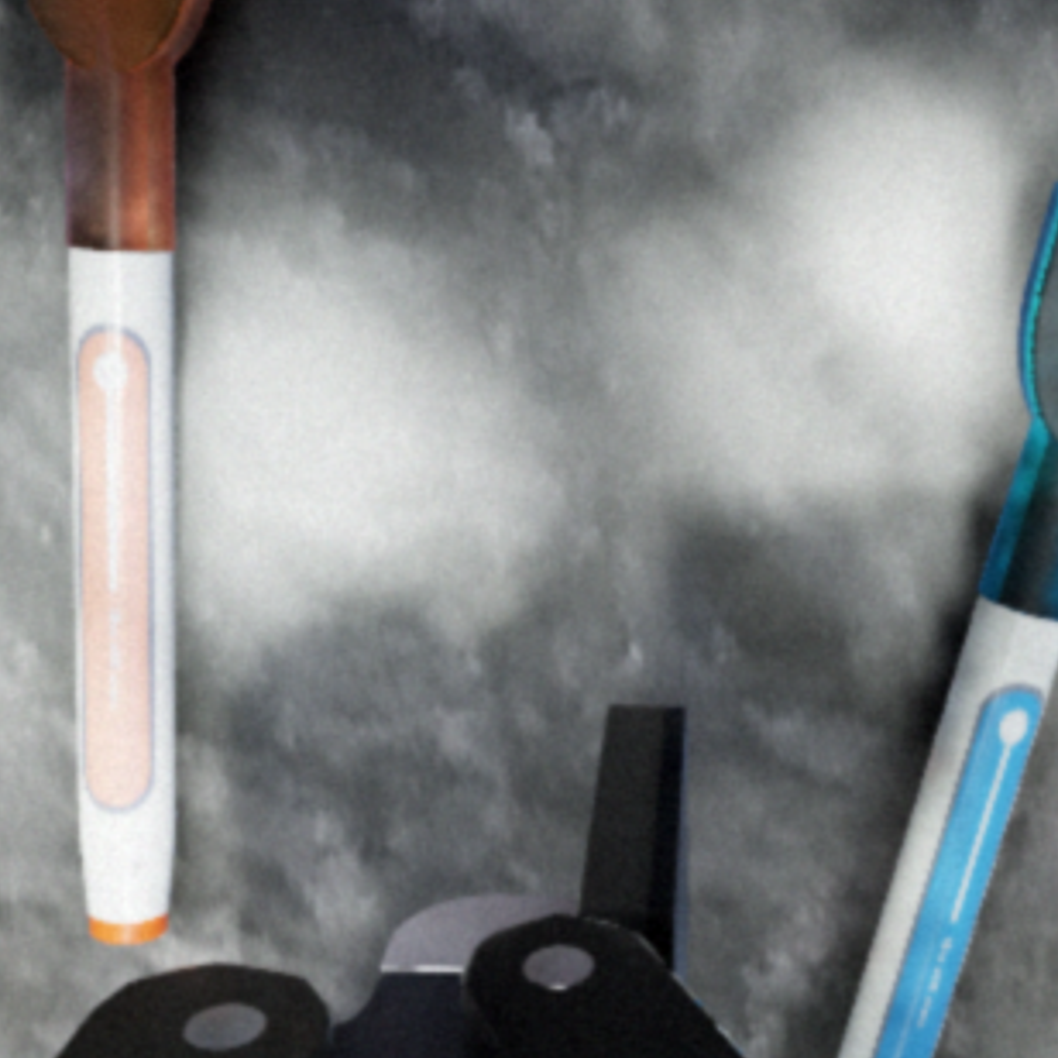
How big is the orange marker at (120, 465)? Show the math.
Actual size ~ 9.0 cm
Endpoints: (120, 72), (120, 943)
Size in the image = 943 - 72 = 871 px
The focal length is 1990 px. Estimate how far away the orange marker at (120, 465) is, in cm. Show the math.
Distance = focal length * actual size / size in the image = 1990 * 9.0 / 871 = 20.6 cm
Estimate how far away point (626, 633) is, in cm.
21.5
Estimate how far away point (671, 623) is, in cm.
21.5
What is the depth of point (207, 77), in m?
0.20
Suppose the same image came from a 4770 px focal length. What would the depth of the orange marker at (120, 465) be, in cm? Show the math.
Distance = focal length * actual size / size in the image = 4770 * 9.0 / 871 = 49.3 cm
